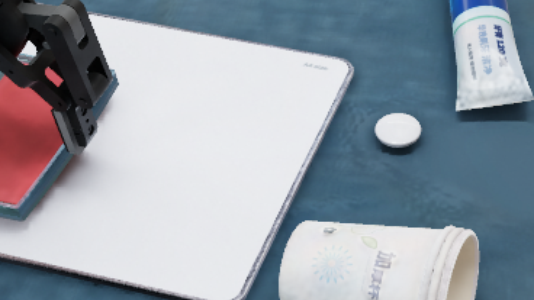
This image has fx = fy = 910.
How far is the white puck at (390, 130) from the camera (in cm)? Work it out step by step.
Real span ≈ 3.0 cm
Opposite edges: (374, 130), (420, 130)
Apparent span = 420 − 374 = 46 px
Depth = focal length × real span ÷ apparent span = 910 × 3.0 ÷ 46 = 59.3 cm
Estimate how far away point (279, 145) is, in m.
0.58
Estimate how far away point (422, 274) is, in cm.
43.8
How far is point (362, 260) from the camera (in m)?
0.45
